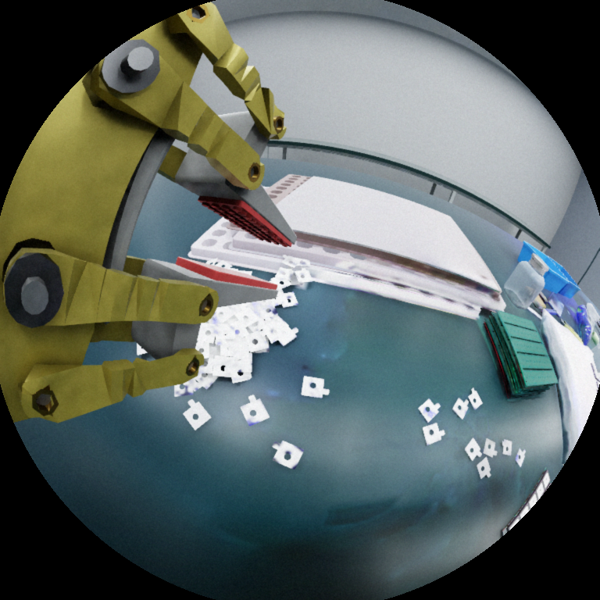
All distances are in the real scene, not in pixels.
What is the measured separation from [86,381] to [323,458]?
0.509 feet

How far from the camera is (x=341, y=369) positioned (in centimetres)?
18.2

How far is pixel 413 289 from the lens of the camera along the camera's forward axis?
0.25 m

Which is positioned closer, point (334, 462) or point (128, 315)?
point (128, 315)

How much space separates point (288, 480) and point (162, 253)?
32.7 centimetres

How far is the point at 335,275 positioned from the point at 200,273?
0.20 meters

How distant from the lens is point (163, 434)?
12.1 cm

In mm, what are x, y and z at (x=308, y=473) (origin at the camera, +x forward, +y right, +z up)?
(118, 6, -123)

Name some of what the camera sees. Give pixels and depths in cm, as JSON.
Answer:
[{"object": "stacked trays", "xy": [437, 304], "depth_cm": 24.7}, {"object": "flat cover", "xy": [315, 212], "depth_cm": 30.0}, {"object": "green board", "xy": [519, 326], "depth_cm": 19.5}]

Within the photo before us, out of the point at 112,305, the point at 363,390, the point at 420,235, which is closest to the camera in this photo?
the point at 112,305

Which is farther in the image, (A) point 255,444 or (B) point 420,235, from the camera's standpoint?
(B) point 420,235

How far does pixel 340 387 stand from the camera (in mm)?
169

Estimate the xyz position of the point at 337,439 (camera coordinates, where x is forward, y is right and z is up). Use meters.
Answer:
(0.138, 0.028, -0.106)

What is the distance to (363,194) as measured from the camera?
409mm

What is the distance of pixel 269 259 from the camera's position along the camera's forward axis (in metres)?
0.26

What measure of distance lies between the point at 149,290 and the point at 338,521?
17.6 centimetres

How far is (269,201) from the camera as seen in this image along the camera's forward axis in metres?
0.07

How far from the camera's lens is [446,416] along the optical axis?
0.489ft
